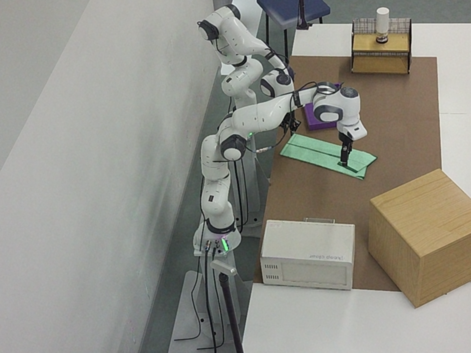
<question>What is the direct line distance between the white toaster oven at (x=283, y=251) and the shelf at (x=382, y=57)?</question>
<answer>5.2ft</answer>
<question>will need to grip the white toaster oven, how wide is it</question>
<answer>1.2ft</answer>
<question>Of the shelf and the wooden box at (x=431, y=231), which lies nearer to the camera?</question>
<answer>the wooden box</answer>
